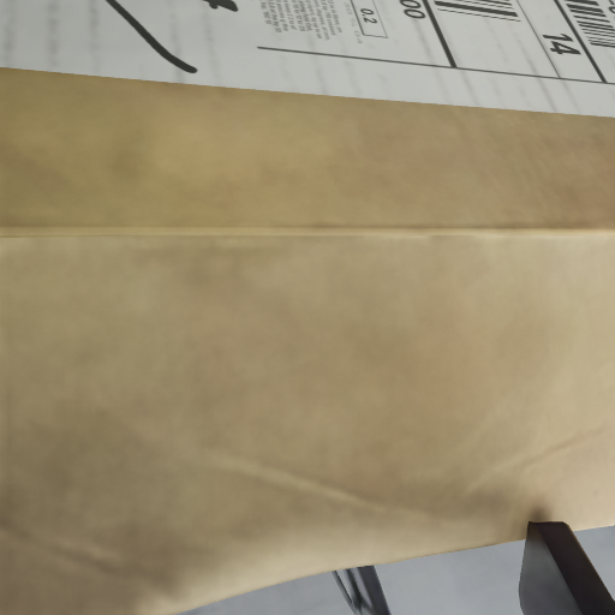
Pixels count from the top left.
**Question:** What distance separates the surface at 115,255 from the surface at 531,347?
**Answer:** Estimated: 7.3 cm.

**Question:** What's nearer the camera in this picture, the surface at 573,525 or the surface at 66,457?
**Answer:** The surface at 66,457 is in front.

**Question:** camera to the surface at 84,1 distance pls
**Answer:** Looks like 9.7 cm.

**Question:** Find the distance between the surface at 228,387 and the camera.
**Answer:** Approximately 9.0 cm.

